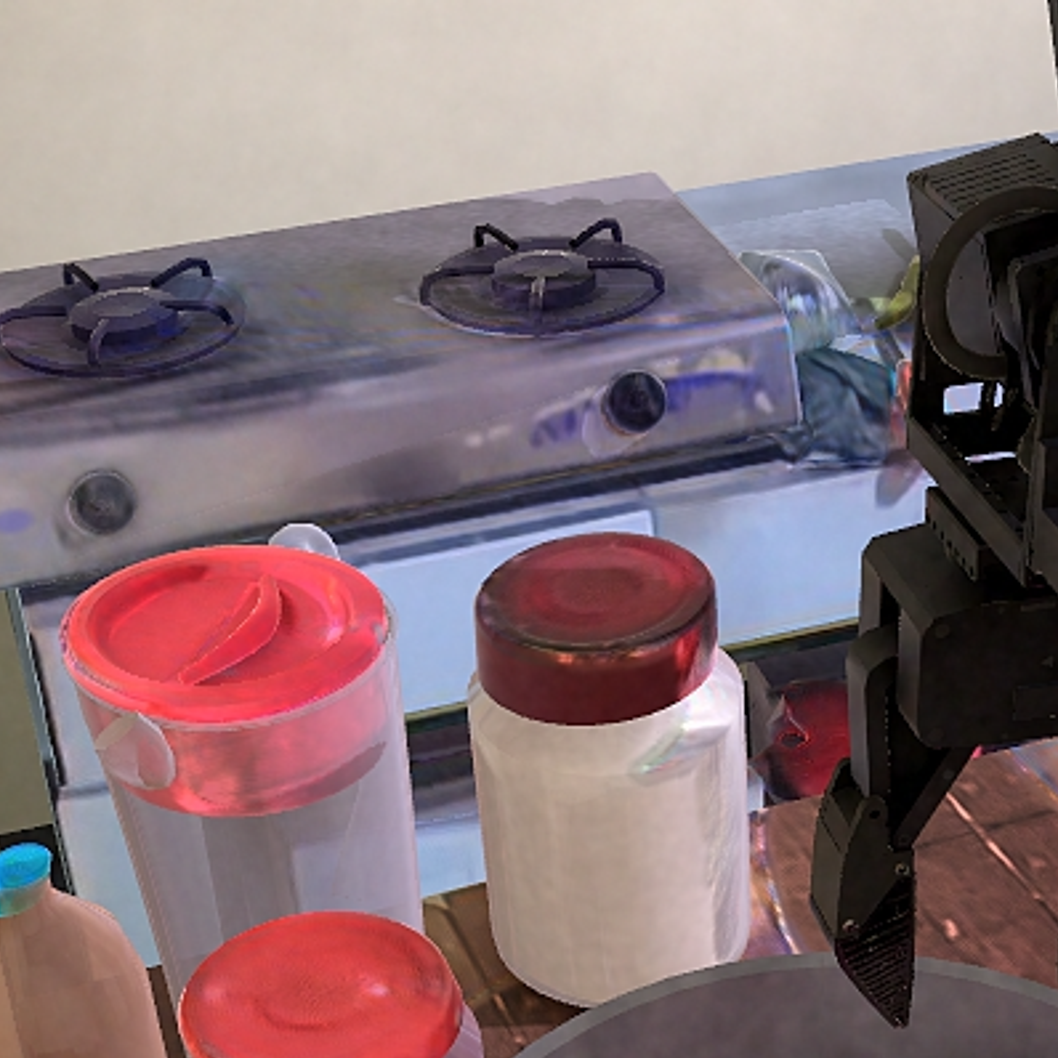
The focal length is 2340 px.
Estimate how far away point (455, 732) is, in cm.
221.4
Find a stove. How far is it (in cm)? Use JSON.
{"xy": [200, 315], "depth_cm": 192.2}
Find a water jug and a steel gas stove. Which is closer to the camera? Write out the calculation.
Water jug: pixel (309, 798), depth ≈ 92.0 cm
Steel gas stove: pixel (370, 408), depth ≈ 182.0 cm
Depths: 92.0 < 182.0
Closer: water jug
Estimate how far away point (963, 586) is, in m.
0.676
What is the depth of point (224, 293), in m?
1.949
